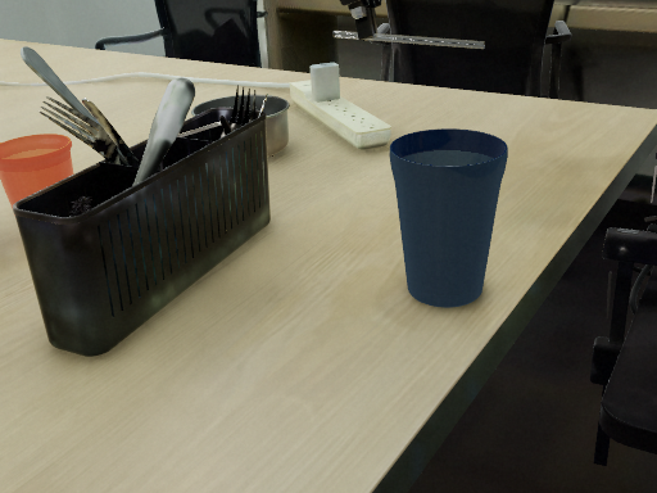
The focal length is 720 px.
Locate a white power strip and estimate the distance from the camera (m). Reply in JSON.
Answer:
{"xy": [377, 131], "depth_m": 0.886}

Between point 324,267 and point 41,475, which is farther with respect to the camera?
point 324,267

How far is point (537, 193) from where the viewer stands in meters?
0.751

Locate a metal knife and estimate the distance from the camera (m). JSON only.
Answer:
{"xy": [64, 94], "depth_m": 0.547}

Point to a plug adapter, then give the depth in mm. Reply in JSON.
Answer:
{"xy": [322, 81], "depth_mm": 999}

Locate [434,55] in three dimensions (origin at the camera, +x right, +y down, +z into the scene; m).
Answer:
(0.271, -0.488, 1.856)

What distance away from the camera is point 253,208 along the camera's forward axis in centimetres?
67.5

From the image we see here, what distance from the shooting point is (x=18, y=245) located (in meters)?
0.697

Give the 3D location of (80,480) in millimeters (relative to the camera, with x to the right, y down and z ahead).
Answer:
(-141, 133, 411)

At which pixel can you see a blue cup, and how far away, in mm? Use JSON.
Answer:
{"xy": [436, 200], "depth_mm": 506}

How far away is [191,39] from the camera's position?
7.763ft

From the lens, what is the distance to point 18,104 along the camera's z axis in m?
1.174

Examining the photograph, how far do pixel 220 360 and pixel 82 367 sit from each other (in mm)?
97

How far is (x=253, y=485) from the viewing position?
401mm

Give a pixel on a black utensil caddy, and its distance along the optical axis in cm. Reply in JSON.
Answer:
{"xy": [189, 238], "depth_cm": 58.8}

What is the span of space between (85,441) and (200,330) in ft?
0.424

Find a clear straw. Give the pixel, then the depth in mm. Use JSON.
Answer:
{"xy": [421, 40], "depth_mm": 921}

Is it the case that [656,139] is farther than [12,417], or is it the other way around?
[656,139]

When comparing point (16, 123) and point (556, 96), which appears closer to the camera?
point (16, 123)

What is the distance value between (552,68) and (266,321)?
1752 mm

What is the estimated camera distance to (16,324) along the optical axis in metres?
0.567

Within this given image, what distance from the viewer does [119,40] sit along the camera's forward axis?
7.769ft

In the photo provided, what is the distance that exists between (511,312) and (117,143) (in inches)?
12.62
